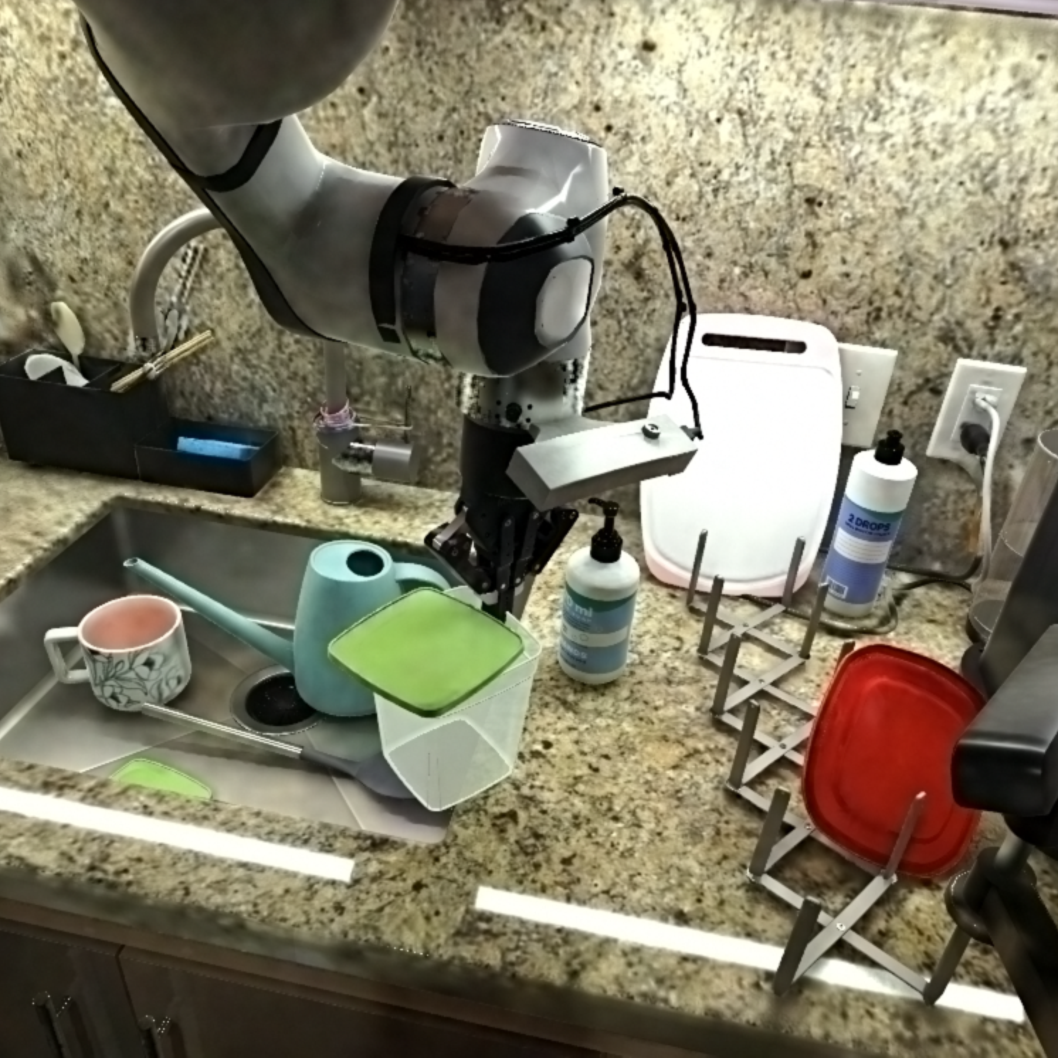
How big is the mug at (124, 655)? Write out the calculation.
Real size ≈ 13.9 cm
Edges: (55, 674), (185, 639)
Size in the image = √((185 − 55)² + (674 − 639)²) = 135 px
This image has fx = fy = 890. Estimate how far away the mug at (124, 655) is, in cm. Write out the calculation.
Depth = focal length × real size ÷ size in the image = 890 × 13.9 ÷ 135 = 91.6 cm
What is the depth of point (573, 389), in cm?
57.6
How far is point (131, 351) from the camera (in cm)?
109.8
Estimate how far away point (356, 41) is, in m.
0.276
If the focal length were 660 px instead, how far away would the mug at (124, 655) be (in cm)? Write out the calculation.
Depth = focal length × real size ÷ size in the image = 660 × 13.9 ÷ 135 = 68.0 cm
